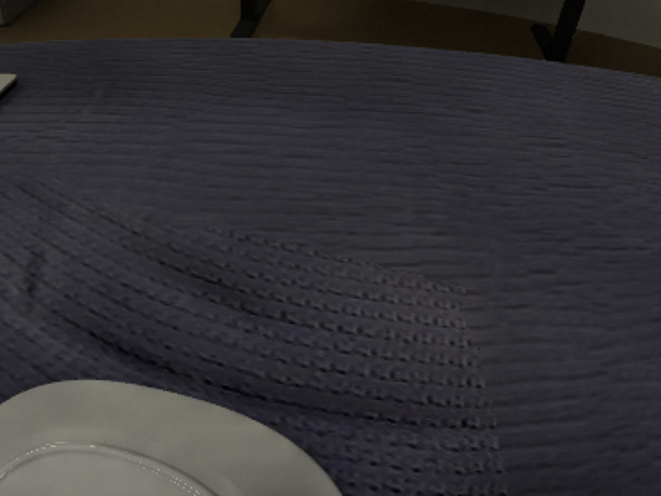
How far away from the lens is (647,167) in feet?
1.16

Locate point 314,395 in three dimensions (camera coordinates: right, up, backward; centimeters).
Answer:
(-0.9, -6.6, -23.0)

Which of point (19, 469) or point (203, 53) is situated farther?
point (203, 53)

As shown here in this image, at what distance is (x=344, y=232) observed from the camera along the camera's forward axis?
0.968 ft

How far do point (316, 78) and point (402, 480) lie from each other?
30.6 centimetres

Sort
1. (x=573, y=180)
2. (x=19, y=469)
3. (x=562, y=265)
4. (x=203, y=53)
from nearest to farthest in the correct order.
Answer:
(x=19, y=469), (x=562, y=265), (x=573, y=180), (x=203, y=53)

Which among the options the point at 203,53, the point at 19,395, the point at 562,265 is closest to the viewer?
the point at 19,395

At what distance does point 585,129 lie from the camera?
38.0 centimetres

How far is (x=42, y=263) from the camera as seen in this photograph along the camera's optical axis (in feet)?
0.88

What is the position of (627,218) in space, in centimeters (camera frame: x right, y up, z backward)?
(20.0, 1.7, -31.3)

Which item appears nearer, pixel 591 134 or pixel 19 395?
pixel 19 395

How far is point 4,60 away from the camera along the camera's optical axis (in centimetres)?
40.7

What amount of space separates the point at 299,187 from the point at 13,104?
0.844ft

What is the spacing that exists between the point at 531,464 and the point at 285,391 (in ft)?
0.38

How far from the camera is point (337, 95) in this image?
38.6 cm

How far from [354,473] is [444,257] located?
0.432 ft

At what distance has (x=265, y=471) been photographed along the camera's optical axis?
0.20 m

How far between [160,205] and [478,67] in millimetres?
299

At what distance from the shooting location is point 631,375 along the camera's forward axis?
0.773 ft

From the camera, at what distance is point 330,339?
0.25 m

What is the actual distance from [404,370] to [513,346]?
0.189 ft

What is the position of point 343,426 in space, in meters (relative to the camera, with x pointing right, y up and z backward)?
(0.004, -0.078, -0.221)

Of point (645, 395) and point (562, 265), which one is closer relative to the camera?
point (645, 395)
